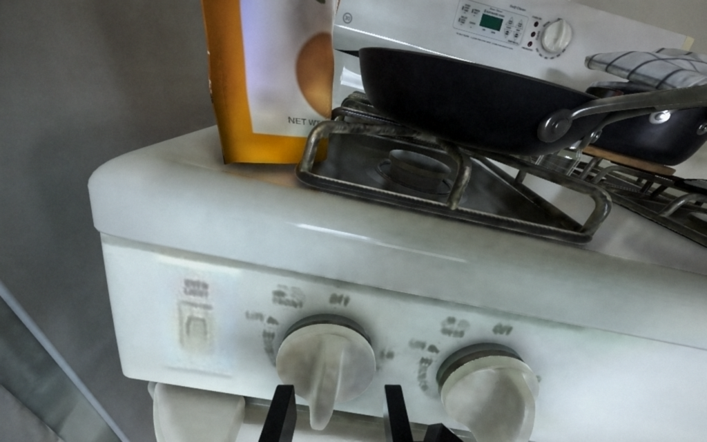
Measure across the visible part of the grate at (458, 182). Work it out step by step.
True span ~ 20.7 cm
Endpoints: (308, 135), (599, 227)
Span in pixels = sqrt((599 - 308)**2 + (227 - 135)**2) = 305 px
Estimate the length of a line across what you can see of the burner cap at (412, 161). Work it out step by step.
True span ~ 6.1 cm
Endpoints: (389, 154), (449, 174)
Span in pixels = sqrt((449 - 389)**2 + (174 - 154)**2) = 63 px
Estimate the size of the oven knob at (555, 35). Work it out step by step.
True span ~ 5.5 cm
Endpoints: (549, 25), (564, 48)
Span in pixels = sqrt((564 - 549)**2 + (48 - 25)**2) = 27 px
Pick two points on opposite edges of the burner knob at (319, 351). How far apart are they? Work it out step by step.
True span ~ 5.2 cm
Endpoints: (299, 320), (351, 399)
Span in pixels = sqrt((351 - 299)**2 + (399 - 320)**2) = 95 px
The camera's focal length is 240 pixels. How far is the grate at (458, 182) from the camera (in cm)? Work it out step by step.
Distance from the camera = focal length * true span / span in pixels = 240 * 20.7 / 305 = 16.3 cm
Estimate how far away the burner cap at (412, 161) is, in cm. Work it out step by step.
Distance from the camera = focal length * true span / span in pixels = 240 * 6.1 / 63 = 23.2 cm
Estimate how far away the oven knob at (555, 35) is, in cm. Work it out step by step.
Distance from the camera = focal length * true span / span in pixels = 240 * 5.5 / 27 = 48.9 cm
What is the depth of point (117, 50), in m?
0.133
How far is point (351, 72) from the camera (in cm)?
55.7
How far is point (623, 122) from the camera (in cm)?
34.6
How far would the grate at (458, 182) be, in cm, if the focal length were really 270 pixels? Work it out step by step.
Distance from the camera = focal length * true span / span in pixels = 270 * 20.7 / 305 = 18.3 cm
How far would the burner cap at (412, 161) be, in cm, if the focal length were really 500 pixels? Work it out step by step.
Distance from the camera = focal length * true span / span in pixels = 500 * 6.1 / 63 = 48.4 cm
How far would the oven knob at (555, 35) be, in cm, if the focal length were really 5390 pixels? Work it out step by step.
Distance from the camera = focal length * true span / span in pixels = 5390 * 5.5 / 27 = 1098.0 cm
